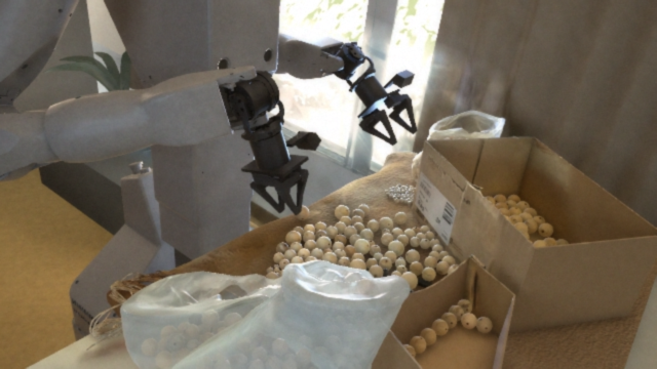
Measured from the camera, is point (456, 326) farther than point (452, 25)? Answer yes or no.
no
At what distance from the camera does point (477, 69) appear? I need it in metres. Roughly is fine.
1.3
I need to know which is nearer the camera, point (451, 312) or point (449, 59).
point (451, 312)
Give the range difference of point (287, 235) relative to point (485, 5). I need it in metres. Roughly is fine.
-0.3
